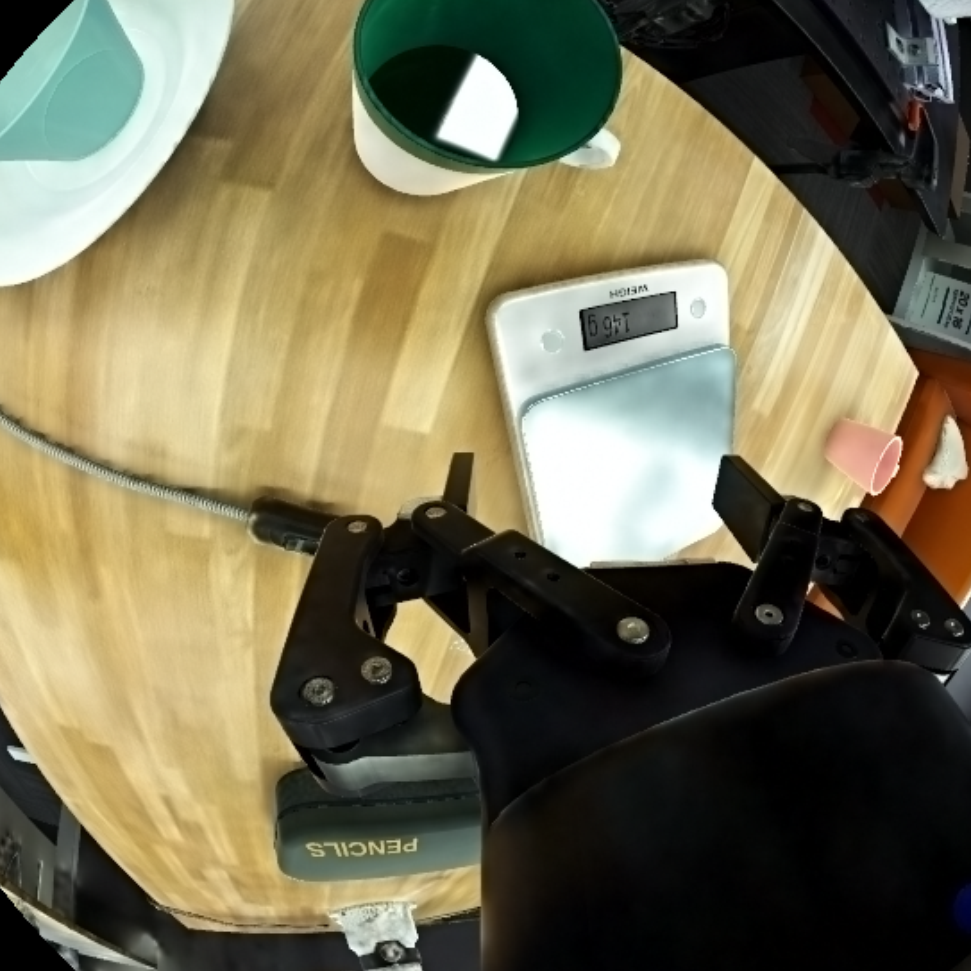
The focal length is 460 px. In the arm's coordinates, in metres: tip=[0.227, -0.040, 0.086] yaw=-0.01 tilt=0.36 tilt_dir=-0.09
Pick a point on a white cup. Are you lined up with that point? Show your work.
White cup: pixel (451, 38)
Spot straight below the gripper: (523, 401)
Error right in the image ≈ -0.040 m
Error up in the image ≈ 0.167 m
Image right, in the arm's axes = (cos(yaw), sin(yaw)) = (cos(-0.01), sin(-0.01)) = (1.000, -0.010)
Image up, in the arm's axes = (-sin(yaw), cos(yaw)) = (0.010, 1.000)
Move = error right × image right + error up × image up = -0.040 × (1.000, -0.010) + 0.167 × (0.010, 1.000) = (-0.038, 0.167) m
Goal = tip + move = (0.227, -0.040) + (-0.038, 0.167) = (0.189, 0.127) m
Length of the move = √((-0.038)² + 0.167²) = 0.171 m
Lined up (within 0.02 m)? 0.171 ≥ 0.02, so no
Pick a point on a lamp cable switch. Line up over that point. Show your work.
Lamp cable switch: pixel (304, 537)
Spot straight below the gripper: (523, 401)
Error right in the image ≈ -0.116 m
Error up in the image ≈ -0.052 m
Image right, in the arm's axes = (cos(yaw), sin(yaw)) = (cos(-0.01), sin(-0.01)) = (1.000, -0.010)
Image up, in the arm's axes = (-sin(yaw), cos(yaw)) = (0.010, 1.000)
Move = error right × image right + error up × image up = -0.116 × (1.000, -0.010) + (-0.052) × (0.010, 1.000) = (-0.117, -0.051) m
Goal = tip + move = (0.227, -0.040) + (-0.117, -0.051) = (0.110, -0.091) m
Length of the move = √((-0.117)² + (-0.051)²) = 0.128 m
Already lined up (within 0.02 m)? 0.128 ≥ 0.02, so no
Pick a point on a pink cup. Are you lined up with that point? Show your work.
Pink cup: pixel (862, 453)
Spot straight below the gripper: (523, 401)
Error right in the image ≈ 0.328 m
Error up in the image ≈ -0.064 m
Image right, in the arm's axes = (cos(yaw), sin(yaw)) = (cos(-0.01), sin(-0.01)) = (1.000, -0.010)
Image up, in the arm's axes = (-sin(yaw), cos(yaw)) = (0.010, 1.000)
Move = error right × image right + error up × image up = 0.328 × (1.000, -0.010) + (-0.064) × (0.010, 1.000) = (0.327, -0.067) m
Goal = tip + move = (0.227, -0.040) + (0.327, -0.067) = (0.554, -0.107) m
Length of the move = √(0.327² + (-0.067)²) = 0.334 m
Lined up (within 0.02 m)? 0.334 ≥ 0.02, so no
